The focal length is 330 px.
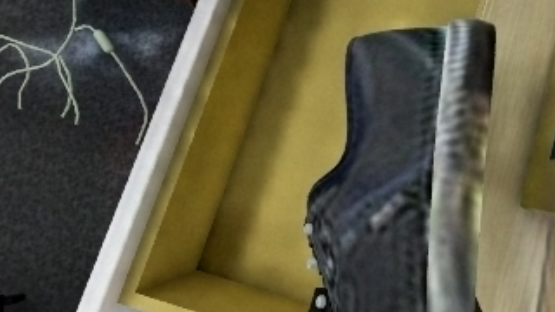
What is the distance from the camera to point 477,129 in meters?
0.112

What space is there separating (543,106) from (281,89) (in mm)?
314

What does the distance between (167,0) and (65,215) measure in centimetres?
81.5

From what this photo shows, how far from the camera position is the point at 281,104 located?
1.475 ft

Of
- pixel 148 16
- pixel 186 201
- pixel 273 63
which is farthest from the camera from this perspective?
pixel 148 16

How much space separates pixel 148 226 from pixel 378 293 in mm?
294

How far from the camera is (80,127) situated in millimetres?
1432

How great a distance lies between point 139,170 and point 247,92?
5.72 inches

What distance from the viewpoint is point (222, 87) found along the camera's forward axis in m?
0.386

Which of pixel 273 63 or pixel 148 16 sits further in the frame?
pixel 148 16

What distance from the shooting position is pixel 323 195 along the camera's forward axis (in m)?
0.156

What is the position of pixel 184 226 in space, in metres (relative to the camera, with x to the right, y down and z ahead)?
(-0.084, 0.075, 0.406)

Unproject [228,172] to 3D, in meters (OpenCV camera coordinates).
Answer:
(-0.047, 0.021, 0.454)

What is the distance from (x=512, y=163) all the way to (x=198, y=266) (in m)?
0.380

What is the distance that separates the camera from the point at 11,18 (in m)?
1.581

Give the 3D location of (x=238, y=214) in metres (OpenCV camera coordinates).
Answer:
(-0.035, 0.072, 0.450)

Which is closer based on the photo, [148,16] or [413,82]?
[413,82]

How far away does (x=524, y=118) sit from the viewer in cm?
20.9

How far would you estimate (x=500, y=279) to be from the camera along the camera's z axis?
0.203m

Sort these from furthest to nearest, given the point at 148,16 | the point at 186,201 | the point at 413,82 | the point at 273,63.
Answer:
the point at 148,16 → the point at 273,63 → the point at 186,201 → the point at 413,82

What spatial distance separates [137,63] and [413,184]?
1413 millimetres

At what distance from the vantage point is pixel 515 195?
20.5cm
